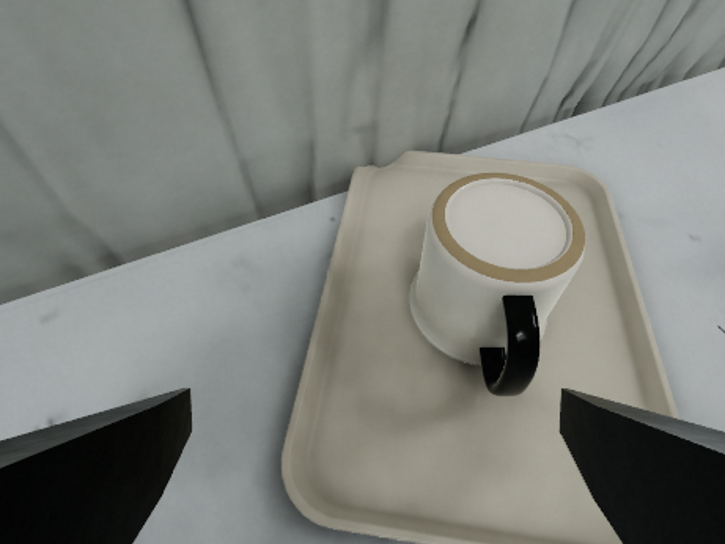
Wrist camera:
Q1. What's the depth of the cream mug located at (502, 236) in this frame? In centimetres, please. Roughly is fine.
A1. Around 19 cm.

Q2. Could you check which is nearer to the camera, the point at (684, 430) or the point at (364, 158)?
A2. The point at (684, 430).

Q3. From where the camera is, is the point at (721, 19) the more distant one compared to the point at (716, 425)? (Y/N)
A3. Y.

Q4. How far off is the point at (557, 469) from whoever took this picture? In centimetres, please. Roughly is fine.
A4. Around 20 cm.

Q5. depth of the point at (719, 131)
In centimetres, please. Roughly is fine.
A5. Around 36 cm.

